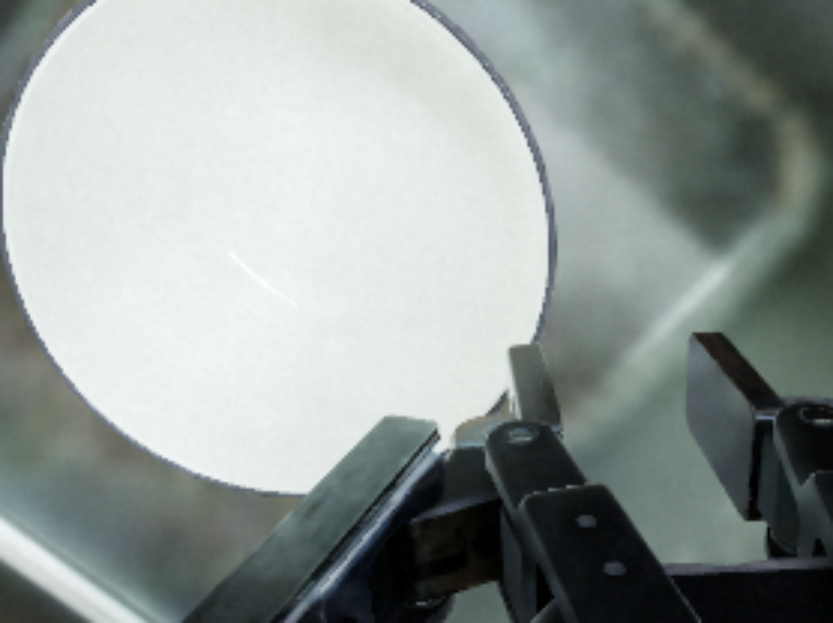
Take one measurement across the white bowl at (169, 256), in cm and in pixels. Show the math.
Physical span ~ 15.3 cm
Opposite edges: (12, 286), (535, 141)
Apparent span = sqrt((535 - 12)**2 + (286 - 141)**2) = 543 px
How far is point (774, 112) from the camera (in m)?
0.284
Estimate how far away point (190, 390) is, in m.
0.265
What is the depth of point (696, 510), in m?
0.238
